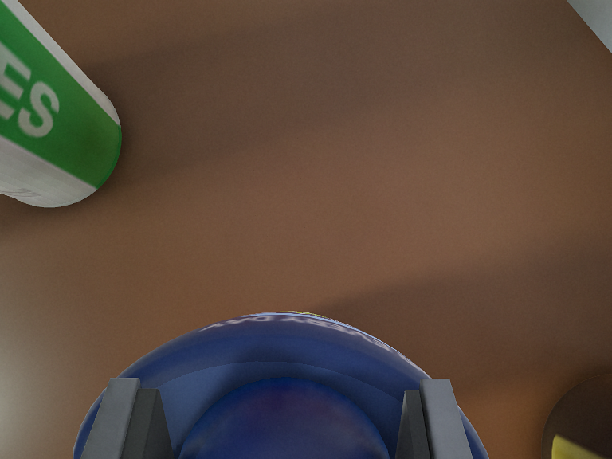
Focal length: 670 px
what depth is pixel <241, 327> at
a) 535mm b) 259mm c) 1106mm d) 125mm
d)

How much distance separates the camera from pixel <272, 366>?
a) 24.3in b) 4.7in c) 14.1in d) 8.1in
b)

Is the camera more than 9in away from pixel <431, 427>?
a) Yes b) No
b)

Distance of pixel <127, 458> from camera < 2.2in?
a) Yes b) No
b)

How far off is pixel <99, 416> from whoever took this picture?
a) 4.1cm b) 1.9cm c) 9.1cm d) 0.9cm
c)

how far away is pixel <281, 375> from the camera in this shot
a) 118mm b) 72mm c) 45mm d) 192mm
a)

